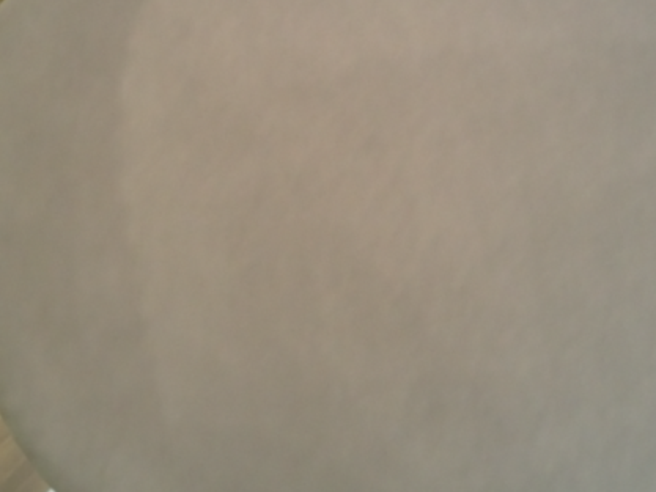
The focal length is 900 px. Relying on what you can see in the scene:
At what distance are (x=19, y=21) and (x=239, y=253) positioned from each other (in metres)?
0.030

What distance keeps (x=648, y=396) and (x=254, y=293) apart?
33 millimetres

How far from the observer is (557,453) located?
7.2cm

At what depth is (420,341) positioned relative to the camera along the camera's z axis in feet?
0.238

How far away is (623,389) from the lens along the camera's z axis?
73 millimetres

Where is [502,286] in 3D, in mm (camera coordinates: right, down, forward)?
(14, 3, 74)

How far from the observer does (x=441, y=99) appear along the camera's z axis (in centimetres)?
7.8

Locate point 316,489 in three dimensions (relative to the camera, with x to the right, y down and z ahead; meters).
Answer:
(-0.001, 0.019, 0.070)

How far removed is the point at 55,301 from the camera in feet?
0.238

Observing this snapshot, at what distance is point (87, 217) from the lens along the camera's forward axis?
0.074 metres

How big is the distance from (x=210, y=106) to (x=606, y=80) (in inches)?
1.37

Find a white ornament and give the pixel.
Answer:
(365, 189)

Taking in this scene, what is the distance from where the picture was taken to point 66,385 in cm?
7.1

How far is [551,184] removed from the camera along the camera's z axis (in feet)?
0.252
